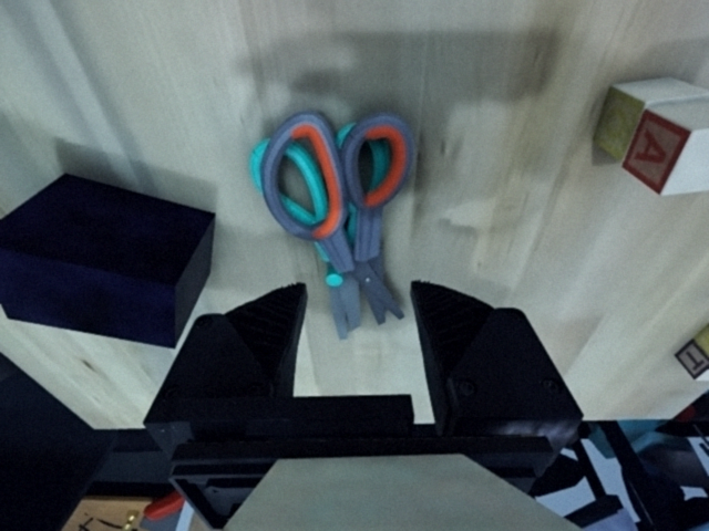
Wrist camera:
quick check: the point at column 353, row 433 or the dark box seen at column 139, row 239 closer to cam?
The point at column 353, row 433
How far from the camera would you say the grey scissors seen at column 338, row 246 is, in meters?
Roughly 0.233 meters
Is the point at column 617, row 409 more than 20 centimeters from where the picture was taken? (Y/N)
Y
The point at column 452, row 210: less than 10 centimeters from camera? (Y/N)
N
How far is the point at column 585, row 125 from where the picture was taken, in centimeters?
Roughly 19.9 centimeters
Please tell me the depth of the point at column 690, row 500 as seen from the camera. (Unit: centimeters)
Roughly 103.9 centimeters
